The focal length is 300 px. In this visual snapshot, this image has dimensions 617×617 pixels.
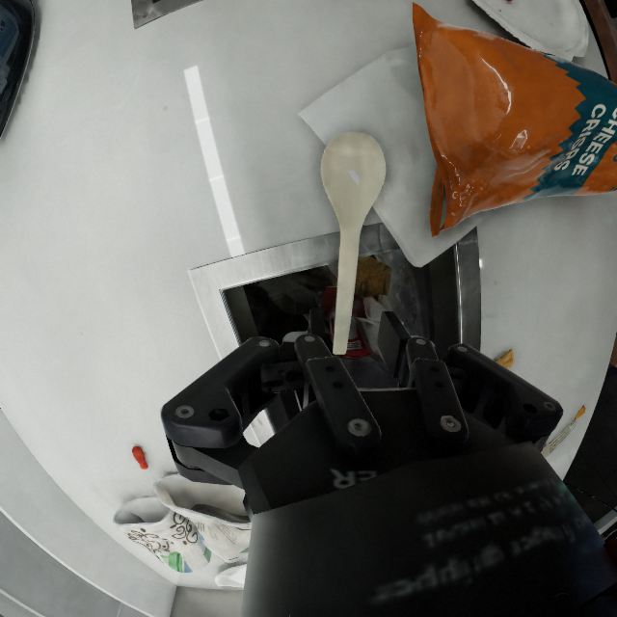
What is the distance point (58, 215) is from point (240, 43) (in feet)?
0.56

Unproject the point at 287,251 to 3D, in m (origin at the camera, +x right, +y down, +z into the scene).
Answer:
(-0.012, -0.034, 0.177)

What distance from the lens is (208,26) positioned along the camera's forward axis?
0.404 ft

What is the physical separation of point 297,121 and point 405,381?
0.491 ft

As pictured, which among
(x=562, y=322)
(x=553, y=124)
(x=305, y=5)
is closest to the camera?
(x=553, y=124)

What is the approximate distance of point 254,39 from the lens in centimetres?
12.9

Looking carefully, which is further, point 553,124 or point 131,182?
point 131,182

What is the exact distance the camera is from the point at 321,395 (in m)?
0.08

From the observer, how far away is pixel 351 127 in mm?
151

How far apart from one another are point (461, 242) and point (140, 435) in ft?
1.00

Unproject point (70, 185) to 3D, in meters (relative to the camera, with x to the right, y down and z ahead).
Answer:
(-0.167, -0.086, 0.154)

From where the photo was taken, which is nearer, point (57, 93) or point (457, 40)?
point (457, 40)

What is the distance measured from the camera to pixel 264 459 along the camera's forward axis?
67 millimetres

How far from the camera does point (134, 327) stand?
0.634 ft

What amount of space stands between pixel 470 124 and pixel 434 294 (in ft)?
0.50

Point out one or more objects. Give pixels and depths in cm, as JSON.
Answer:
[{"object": "orange chips bag", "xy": [526, 120], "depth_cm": 8.9}, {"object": "beige spoon", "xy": [335, 179], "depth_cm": 16.0}]

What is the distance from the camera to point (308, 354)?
0.366ft

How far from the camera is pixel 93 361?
20.3cm
